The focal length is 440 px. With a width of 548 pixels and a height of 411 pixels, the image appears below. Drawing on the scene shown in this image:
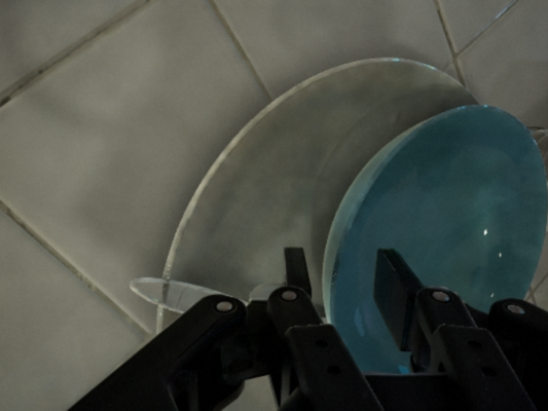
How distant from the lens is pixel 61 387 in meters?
0.19

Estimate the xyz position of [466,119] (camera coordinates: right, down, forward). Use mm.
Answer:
(89, -40, 204)

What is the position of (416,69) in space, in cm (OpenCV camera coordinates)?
(6.5, -6.2, 19.9)

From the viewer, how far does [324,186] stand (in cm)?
21.8

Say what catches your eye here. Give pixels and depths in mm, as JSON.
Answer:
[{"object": "white utensil", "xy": [176, 301], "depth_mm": 167}]

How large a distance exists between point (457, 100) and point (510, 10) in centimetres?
9.4

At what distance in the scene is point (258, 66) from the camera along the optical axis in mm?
195

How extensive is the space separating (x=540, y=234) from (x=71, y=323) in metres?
0.24

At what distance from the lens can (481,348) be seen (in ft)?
0.31

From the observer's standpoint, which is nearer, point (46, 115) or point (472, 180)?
point (46, 115)

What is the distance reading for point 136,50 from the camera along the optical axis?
16.9 centimetres

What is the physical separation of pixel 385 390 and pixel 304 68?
0.15 meters

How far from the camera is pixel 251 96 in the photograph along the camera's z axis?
19.7 cm

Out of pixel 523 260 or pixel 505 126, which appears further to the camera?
pixel 523 260

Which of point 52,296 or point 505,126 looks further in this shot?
point 505,126

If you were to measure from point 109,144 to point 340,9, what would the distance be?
0.405 ft

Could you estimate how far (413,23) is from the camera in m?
0.23

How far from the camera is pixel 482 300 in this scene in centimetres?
25.5
